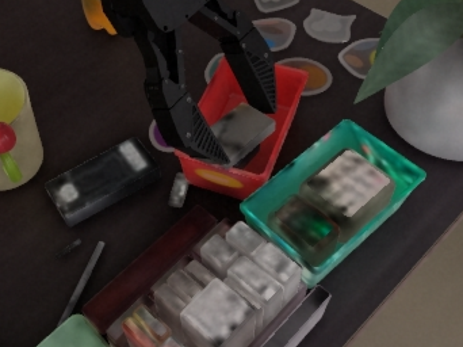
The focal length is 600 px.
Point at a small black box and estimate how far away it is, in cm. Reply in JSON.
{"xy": [117, 171], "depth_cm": 60.9}
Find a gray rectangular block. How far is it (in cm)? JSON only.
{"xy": [252, 126], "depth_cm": 53.4}
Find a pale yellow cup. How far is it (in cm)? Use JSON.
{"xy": [10, 145], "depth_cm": 53.4}
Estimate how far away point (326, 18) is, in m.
0.74
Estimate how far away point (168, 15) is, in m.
0.44
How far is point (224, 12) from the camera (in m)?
0.50
